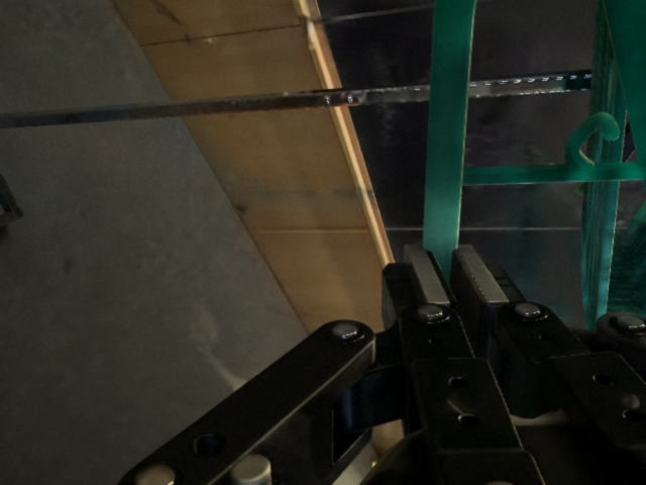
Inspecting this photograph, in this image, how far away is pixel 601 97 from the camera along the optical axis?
1.960ft

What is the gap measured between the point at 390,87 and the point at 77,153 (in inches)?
47.41

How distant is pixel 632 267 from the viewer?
0.753 meters

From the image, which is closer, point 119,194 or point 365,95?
point 365,95

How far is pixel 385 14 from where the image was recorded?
5.984ft

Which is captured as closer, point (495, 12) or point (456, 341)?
point (456, 341)

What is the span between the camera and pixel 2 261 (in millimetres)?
1569

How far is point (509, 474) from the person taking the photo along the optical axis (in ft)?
0.234

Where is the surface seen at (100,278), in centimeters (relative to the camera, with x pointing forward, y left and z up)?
(192.2, 71.5, -11.5)

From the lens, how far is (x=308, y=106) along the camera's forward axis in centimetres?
103.2

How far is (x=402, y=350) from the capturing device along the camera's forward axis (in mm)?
118

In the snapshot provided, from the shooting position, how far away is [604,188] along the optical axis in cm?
56.9

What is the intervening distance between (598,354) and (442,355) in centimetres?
2.6

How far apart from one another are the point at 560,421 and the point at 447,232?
6.7 cm

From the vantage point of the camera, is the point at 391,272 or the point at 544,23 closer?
the point at 391,272

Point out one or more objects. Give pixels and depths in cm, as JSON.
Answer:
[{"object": "green hanger", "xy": [443, 127], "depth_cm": 14.4}, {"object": "clothes rack", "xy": [419, 94], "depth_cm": 96.4}]

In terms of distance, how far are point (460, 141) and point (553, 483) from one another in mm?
86

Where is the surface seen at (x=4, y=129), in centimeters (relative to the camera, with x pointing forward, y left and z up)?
(157.3, 83.7, 29.6)
